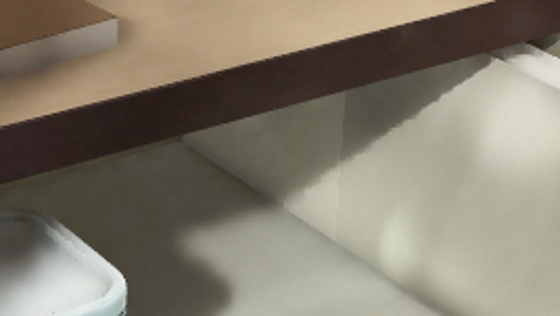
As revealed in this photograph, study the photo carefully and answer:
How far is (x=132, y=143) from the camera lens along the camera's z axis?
26.10 inches

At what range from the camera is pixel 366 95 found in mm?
860

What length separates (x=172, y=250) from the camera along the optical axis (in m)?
0.891

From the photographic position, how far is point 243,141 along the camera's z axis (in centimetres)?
95.3

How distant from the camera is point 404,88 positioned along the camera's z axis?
0.837 meters

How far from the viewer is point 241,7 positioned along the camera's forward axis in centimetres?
73.5

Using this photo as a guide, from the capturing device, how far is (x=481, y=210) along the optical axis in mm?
813

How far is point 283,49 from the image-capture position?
0.698 m
